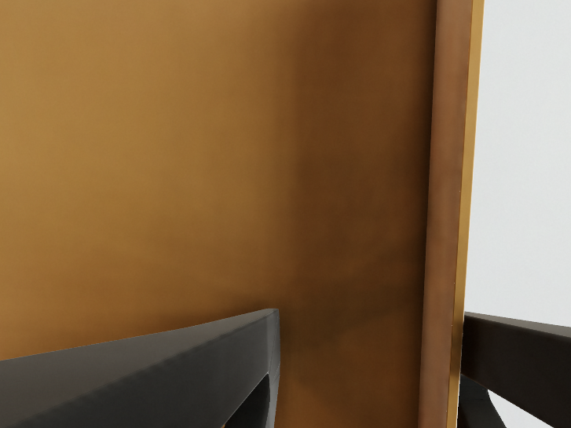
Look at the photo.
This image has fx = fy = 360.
Give the depth of the spot at (241, 421) relative to the camera. Tell me briefly.

The spot at (241, 421) sits about 6.1 cm away.

Give the depth of the spot at (189, 347) relative to the camera. Tell me briefly.

The spot at (189, 347) sits about 3.2 cm away.

Give the depth of the spot at (108, 272) relative to the camera. Tell me briefly.

The spot at (108, 272) sits about 8.3 cm away.

